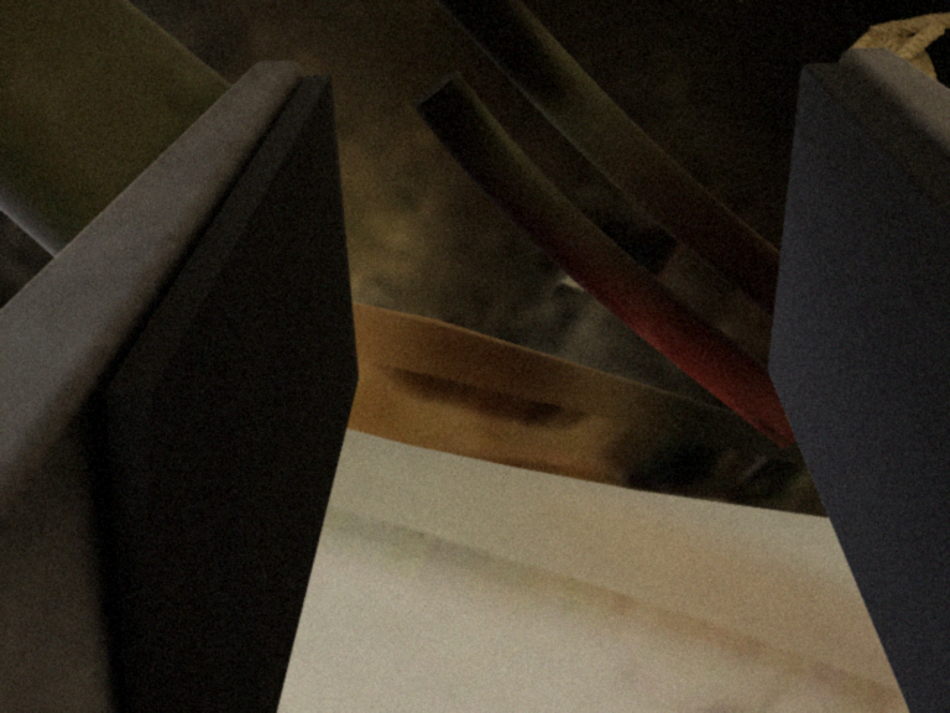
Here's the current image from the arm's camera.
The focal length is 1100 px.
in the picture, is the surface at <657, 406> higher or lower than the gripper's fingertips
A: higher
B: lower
B: lower

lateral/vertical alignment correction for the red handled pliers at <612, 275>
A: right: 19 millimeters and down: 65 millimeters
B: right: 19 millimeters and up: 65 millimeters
A: right: 19 millimeters and down: 65 millimeters

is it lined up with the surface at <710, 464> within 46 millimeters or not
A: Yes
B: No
B: No

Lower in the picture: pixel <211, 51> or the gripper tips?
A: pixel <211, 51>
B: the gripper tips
B: the gripper tips

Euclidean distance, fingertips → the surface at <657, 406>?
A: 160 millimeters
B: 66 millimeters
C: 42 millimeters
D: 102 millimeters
A: 160 millimeters

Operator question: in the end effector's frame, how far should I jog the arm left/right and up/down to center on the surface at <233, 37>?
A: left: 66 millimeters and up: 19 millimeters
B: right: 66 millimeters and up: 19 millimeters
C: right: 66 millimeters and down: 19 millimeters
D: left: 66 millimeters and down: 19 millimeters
D: left: 66 millimeters and down: 19 millimeters

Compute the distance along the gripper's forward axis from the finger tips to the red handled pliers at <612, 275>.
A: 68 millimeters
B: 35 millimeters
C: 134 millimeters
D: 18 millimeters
C: 134 millimeters

